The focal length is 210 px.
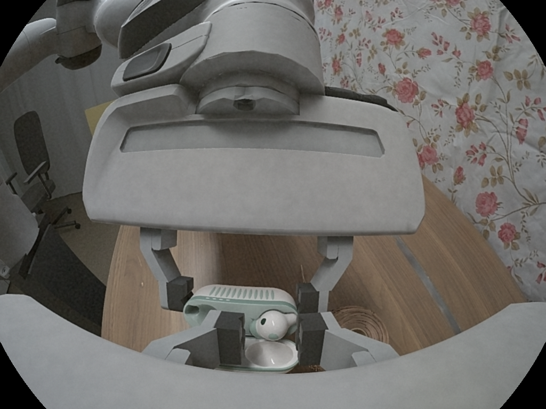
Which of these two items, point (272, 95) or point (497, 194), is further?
point (497, 194)

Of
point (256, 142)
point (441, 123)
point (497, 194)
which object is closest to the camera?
point (256, 142)

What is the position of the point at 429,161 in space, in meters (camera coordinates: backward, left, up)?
(-0.460, -0.431, 0.118)

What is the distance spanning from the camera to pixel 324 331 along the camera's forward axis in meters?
0.065

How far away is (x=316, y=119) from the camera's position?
9.7 centimetres

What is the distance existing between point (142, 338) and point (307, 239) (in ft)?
0.880

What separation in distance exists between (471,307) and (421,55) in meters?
0.602

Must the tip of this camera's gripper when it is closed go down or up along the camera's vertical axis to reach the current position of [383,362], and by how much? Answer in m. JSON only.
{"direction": "up", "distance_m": 0.018}

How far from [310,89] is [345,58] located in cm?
81.8

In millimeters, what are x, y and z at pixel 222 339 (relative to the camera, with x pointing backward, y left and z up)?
(-64, 18, -49)

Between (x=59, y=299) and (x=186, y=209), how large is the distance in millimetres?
519

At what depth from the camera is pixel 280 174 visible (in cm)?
9.3

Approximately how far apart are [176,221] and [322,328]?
77 mm

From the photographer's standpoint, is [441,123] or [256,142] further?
[441,123]

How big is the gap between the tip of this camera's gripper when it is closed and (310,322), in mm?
21

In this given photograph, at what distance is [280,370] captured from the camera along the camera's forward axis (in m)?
0.073

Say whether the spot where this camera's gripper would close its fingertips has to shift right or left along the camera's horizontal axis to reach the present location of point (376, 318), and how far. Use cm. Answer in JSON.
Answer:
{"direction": "right", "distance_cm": 8.7}

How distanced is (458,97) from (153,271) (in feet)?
2.063

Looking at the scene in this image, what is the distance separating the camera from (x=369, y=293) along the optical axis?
24.4 centimetres

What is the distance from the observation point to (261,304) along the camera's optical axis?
9.4cm

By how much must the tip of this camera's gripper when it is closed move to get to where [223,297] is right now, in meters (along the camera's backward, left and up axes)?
(-0.015, 0.024, 0.006)

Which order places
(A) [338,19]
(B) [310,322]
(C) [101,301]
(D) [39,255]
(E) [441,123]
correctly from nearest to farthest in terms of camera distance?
(B) [310,322], (D) [39,255], (E) [441,123], (C) [101,301], (A) [338,19]

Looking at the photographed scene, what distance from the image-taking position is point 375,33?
0.476 metres

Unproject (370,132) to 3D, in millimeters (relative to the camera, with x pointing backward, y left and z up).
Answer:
(-100, -52, 38)

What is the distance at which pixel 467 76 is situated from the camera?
272mm

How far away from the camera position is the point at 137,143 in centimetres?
9.6

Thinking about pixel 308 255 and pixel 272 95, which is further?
pixel 308 255
